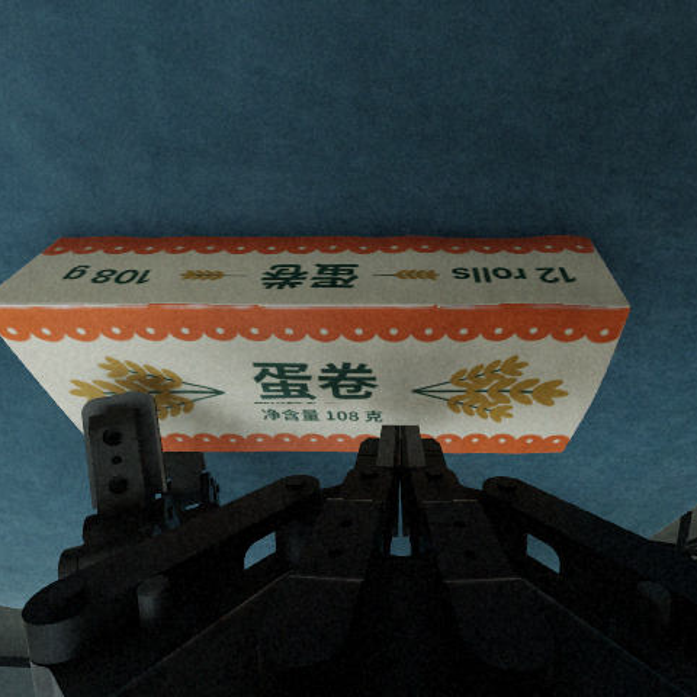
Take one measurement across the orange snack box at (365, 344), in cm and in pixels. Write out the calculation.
Actual span ~ 22.1 cm
Endpoints: (7, 344), (616, 344)
Apparent span = 616 - 7 = 609 px
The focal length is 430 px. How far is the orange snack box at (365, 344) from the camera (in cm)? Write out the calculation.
Distance from the camera = focal length * actual span / apparent span = 430 * 22.1 / 609 = 15.6 cm
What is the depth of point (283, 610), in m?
0.059
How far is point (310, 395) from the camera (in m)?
0.175
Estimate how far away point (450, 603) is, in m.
0.061
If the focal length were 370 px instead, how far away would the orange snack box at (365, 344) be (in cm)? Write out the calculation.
Distance from the camera = focal length * actual span / apparent span = 370 * 22.1 / 609 = 13.4 cm
